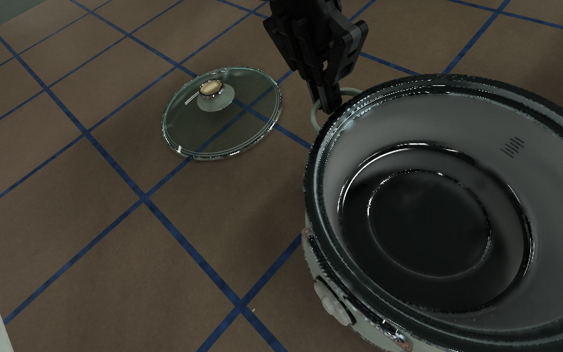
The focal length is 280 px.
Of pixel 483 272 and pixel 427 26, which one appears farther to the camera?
pixel 427 26

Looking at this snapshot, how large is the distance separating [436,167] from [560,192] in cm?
10.3

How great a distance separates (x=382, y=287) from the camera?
0.26m

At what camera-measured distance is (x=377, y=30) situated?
23.11 inches

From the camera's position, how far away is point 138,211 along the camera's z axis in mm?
459

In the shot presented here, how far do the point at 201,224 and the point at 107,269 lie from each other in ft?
0.48

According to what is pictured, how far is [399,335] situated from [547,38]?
62.3cm

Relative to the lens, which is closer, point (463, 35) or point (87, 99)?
point (463, 35)

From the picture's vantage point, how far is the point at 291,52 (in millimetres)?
269

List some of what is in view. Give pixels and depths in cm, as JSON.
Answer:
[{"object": "clear glass lid", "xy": [252, 96], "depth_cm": 51.4}, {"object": "light green pot", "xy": [463, 169], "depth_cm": 30.6}]

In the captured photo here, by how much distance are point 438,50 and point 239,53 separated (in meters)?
0.41

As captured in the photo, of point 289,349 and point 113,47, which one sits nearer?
point 289,349

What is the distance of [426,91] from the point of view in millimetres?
273

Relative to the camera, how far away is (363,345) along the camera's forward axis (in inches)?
12.40

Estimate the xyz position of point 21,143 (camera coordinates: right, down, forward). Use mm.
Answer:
(-542, -68, 597)

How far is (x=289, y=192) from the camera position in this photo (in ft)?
1.40

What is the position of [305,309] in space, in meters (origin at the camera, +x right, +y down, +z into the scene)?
(0.030, 0.162, 0.343)

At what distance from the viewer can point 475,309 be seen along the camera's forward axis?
0.24 m
